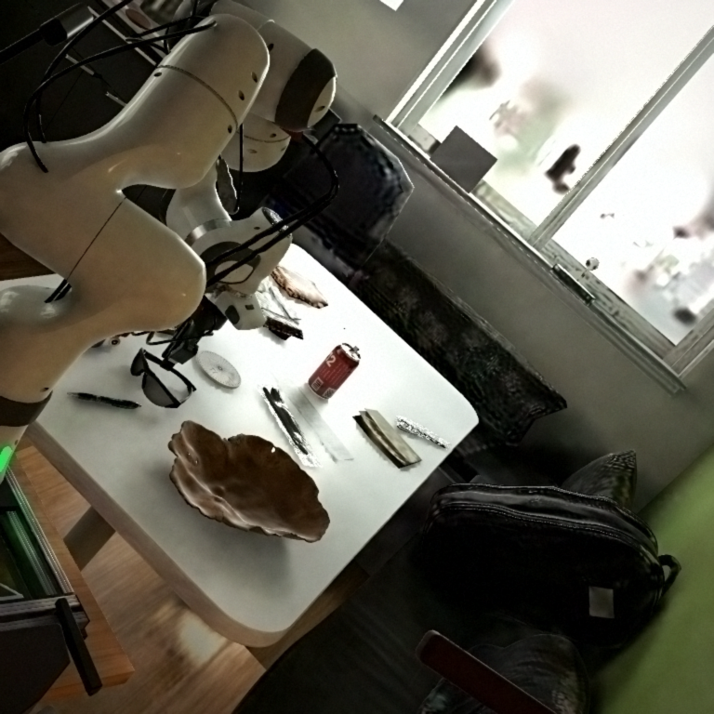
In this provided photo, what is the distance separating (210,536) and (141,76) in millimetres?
1981

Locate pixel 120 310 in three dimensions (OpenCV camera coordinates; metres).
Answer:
(-0.249, -0.048, 0.986)

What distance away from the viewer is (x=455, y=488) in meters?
2.35

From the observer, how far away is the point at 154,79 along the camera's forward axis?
1015mm

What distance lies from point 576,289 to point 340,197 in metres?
0.86

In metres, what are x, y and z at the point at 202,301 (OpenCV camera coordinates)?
(-0.262, -0.093, 1.586)

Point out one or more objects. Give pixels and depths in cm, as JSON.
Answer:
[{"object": "black backpack", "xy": [497, 569], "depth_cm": 211.6}, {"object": "dark plastic cutlery", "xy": [294, 433], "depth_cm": 184.0}, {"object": "white paper strip", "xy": [310, 413], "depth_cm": 198.0}, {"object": "black sunglasses", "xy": [156, 391], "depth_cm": 160.2}, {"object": "wooden bowl", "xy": [269, 492], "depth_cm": 160.4}, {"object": "red soda can", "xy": [336, 360], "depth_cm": 203.8}]

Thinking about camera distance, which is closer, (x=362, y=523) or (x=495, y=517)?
(x=362, y=523)

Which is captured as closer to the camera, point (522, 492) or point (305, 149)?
point (522, 492)

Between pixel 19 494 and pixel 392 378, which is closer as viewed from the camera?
pixel 19 494

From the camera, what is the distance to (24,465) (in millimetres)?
2434

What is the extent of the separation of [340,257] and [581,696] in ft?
5.83

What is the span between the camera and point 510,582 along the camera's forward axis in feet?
6.94

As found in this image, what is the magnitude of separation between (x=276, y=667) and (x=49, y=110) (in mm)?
2208

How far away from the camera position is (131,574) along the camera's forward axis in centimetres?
238.5

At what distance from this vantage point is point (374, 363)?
2455 mm

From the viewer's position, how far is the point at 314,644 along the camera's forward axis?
175.6 cm

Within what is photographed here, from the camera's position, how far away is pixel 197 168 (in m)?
1.02
